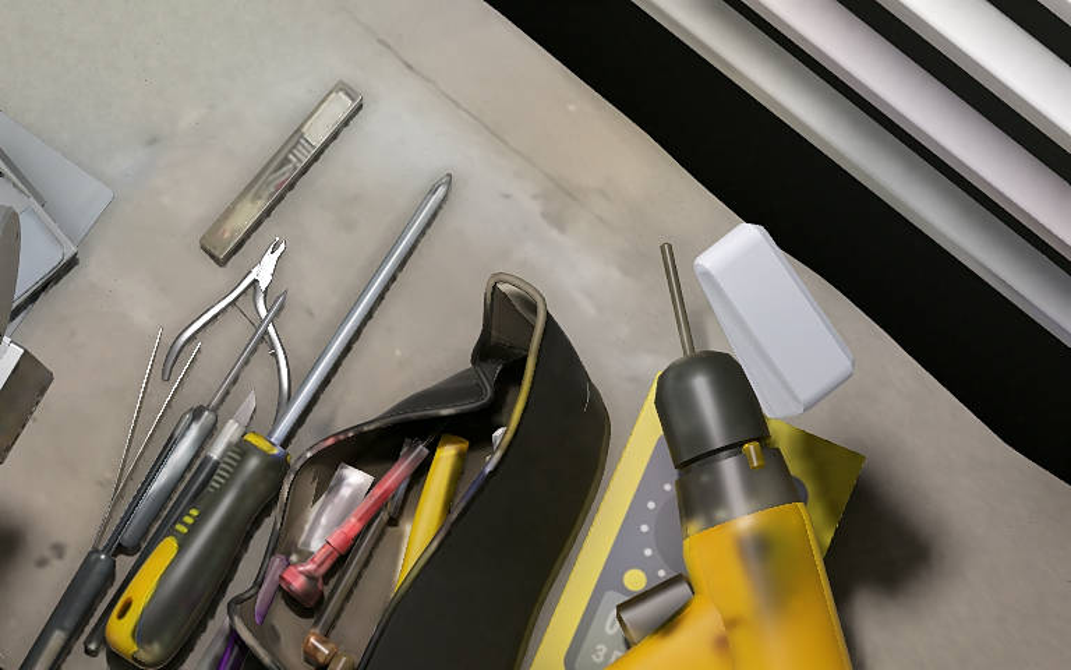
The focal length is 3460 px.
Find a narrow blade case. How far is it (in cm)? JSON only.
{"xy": [297, 148], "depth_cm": 155.2}
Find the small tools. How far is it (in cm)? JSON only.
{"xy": [345, 582], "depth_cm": 152.2}
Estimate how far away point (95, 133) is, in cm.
156.4
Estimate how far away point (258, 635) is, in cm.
152.1
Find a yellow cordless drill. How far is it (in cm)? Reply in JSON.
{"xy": [739, 504], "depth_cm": 143.9}
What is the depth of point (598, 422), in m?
1.526
